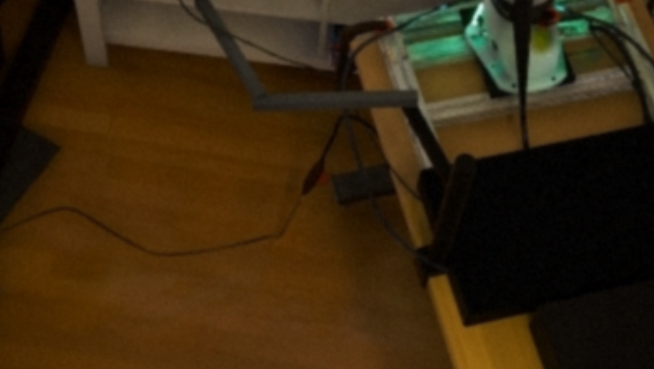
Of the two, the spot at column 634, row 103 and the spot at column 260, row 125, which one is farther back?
The spot at column 260, row 125.
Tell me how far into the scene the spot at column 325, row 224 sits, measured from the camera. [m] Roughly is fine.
About 3.2 metres.
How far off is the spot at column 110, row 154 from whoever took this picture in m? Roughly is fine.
About 3.2 metres.
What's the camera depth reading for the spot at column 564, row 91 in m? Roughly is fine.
About 2.5 metres.
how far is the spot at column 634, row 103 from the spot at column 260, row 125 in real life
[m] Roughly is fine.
About 1.1 metres.
